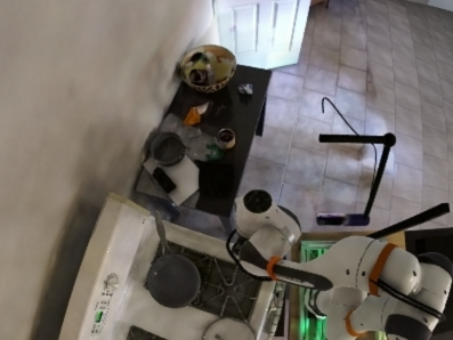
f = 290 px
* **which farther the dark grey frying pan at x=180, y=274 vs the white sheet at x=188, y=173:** white sheet
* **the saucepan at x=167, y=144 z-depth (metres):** 1.46
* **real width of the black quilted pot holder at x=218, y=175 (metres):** 0.17
